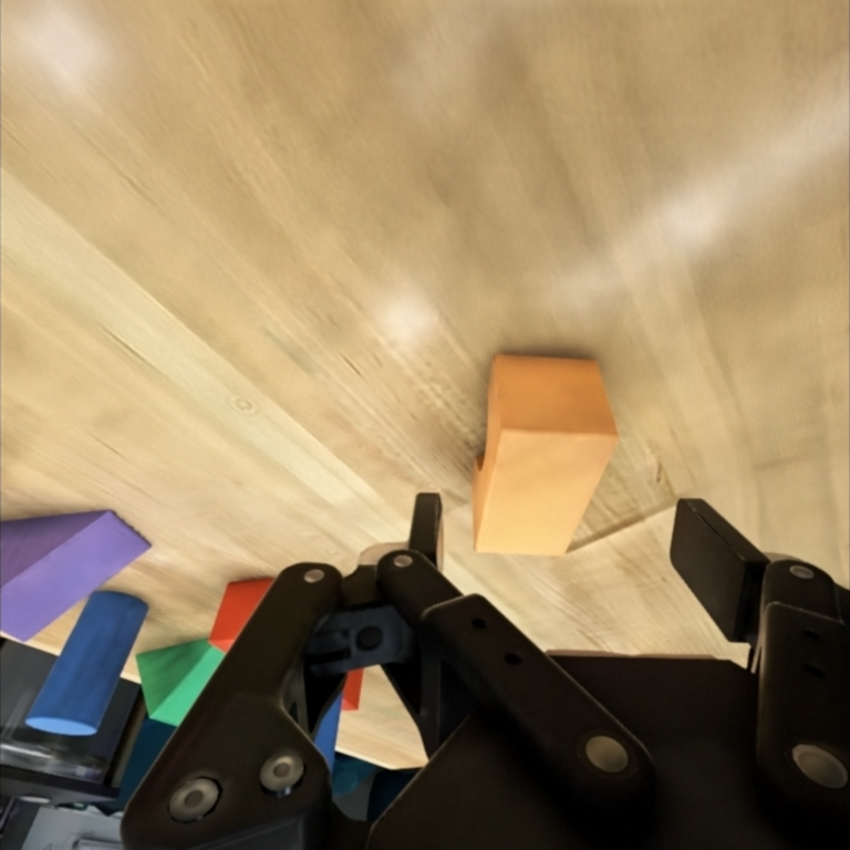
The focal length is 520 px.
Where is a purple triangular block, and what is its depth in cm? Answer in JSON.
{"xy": [68, 559], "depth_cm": 26.9}
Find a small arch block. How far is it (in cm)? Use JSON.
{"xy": [536, 483], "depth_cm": 17.9}
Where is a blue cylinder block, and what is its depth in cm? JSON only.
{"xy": [101, 630], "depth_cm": 33.1}
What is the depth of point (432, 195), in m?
0.148
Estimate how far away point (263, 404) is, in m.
0.213
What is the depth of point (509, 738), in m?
0.072
